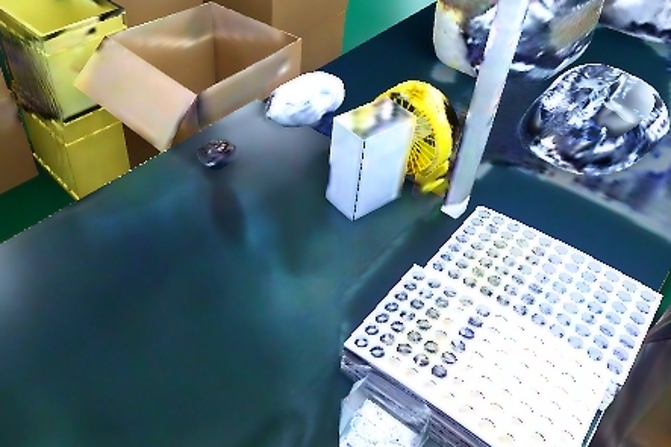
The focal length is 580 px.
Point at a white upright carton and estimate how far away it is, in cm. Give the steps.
Pixel: (377, 153)
Endpoints: (362, 216), (377, 100)
Size in pixels = sqrt((377 - 362)^2 + (216 - 100)^2) = 117 px
True size: about 29.8 cm
Distance = focal length * true size / size in pixels = 580 * 29.8 / 117 = 147.7 cm
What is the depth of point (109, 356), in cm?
117.1
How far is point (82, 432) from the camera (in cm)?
105.2
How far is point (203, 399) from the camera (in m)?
1.10
